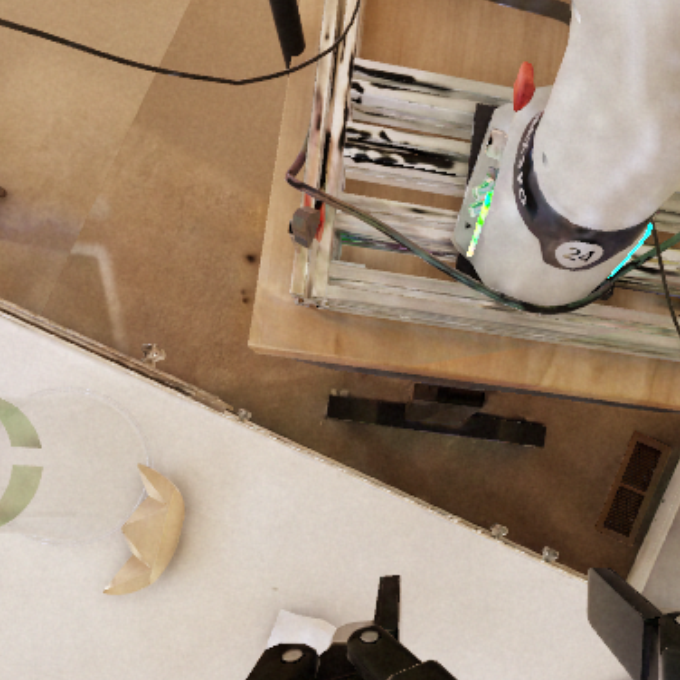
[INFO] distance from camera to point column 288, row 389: 139 cm.
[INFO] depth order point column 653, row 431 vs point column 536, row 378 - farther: Point column 653, row 431.
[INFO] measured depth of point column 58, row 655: 25 cm.
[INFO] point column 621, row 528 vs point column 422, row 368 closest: Point column 422, row 368.
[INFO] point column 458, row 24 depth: 63 cm.
